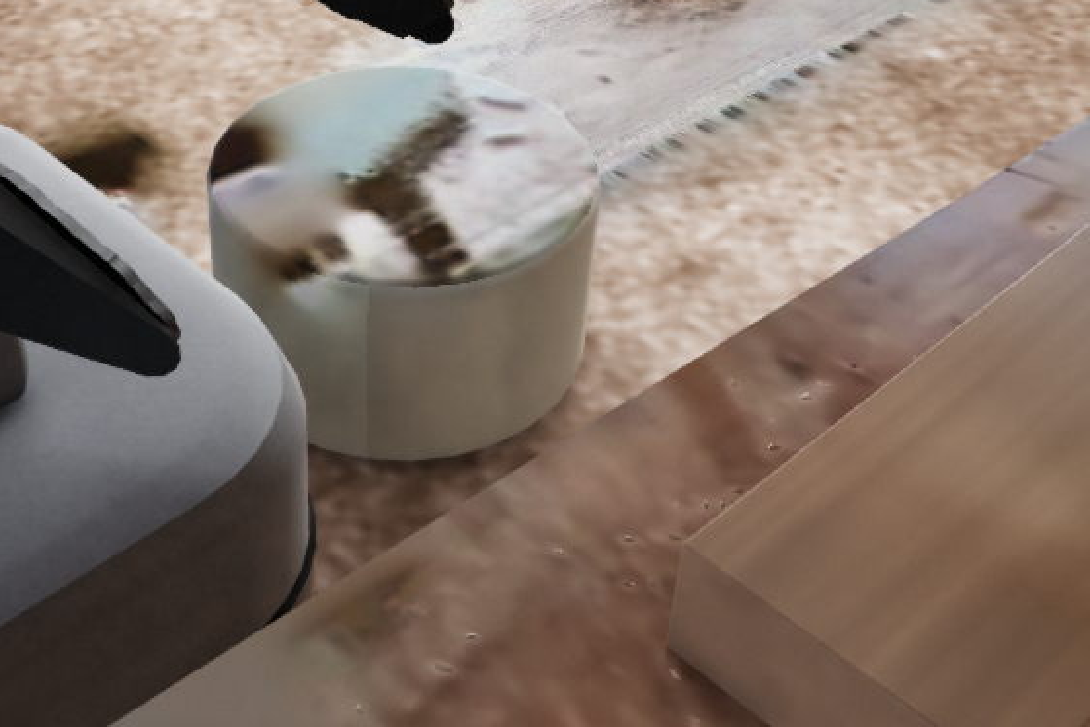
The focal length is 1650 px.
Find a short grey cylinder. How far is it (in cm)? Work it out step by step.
Position in the image: (422, 301)
Opposite edges: (211, 263), (592, 263)
Size in pixels = 592 − 211 = 381 px
Actual size ≈ 33.0 cm
Depth = focal length × actual size ÷ size in pixels = 1650 × 33.0 ÷ 381 = 142.9 cm
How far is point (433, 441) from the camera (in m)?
1.42
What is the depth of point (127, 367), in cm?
20.3
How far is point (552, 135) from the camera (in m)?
1.51
